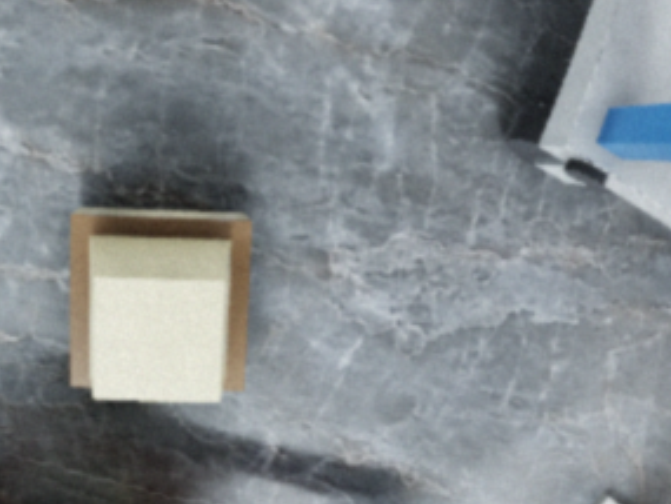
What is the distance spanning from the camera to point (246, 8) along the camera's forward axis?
20.0 cm

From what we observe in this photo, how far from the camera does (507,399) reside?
0.799 ft

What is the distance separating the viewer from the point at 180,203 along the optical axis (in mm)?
205

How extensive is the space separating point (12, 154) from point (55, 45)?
35 mm

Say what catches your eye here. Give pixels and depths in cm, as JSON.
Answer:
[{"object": "beige square container", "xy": [177, 316], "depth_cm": 15.7}]

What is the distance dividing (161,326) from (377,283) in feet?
0.284

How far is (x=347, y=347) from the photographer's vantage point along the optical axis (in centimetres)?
22.5

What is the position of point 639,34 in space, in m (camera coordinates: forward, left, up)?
(0.166, -0.082, 0.053)

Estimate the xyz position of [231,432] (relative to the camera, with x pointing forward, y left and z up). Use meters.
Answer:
(0.221, 0.032, -0.059)

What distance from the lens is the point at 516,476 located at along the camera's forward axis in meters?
0.251

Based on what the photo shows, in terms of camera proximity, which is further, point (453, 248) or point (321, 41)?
point (453, 248)

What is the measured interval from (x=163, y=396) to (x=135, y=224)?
51mm

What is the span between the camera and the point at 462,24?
8.56 inches

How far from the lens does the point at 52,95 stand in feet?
0.625

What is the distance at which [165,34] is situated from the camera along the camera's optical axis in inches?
7.70

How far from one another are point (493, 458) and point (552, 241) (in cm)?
8.0

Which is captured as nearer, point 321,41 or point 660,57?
point 660,57
